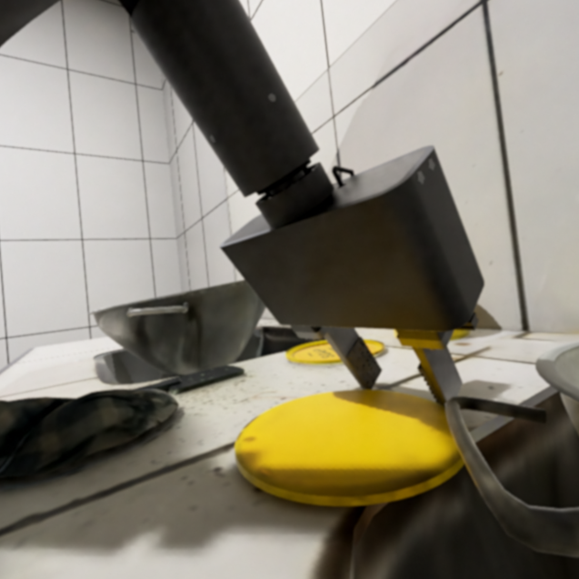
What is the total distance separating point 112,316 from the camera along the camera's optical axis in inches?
20.32

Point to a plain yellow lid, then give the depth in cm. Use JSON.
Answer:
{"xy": [406, 434], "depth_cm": 17.5}

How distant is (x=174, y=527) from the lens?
0.139 meters

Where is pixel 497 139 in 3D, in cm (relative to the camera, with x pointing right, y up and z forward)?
(28.2, 20.4, 43.4)

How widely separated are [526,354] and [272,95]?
1.092 feet

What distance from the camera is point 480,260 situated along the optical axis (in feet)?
1.553

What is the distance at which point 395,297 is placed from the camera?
0.510 feet

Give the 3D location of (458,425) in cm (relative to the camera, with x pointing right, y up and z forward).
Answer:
(6.8, -5.4, 13.4)

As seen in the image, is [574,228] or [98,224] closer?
[574,228]

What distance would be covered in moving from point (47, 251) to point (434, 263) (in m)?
2.012

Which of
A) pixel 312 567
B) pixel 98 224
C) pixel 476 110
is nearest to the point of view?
pixel 312 567

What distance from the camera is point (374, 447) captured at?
167 millimetres

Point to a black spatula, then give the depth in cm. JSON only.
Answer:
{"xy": [185, 384], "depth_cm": 33.8}

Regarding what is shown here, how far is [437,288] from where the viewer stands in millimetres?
140

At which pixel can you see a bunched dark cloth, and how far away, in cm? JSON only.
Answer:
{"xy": [112, 422], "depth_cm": 21.8}

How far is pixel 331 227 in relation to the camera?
14.9cm

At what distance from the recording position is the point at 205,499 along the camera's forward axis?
15.5 cm

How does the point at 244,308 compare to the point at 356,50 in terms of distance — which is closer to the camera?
the point at 244,308

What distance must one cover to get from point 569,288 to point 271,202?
409 millimetres

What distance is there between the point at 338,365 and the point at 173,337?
0.284 meters
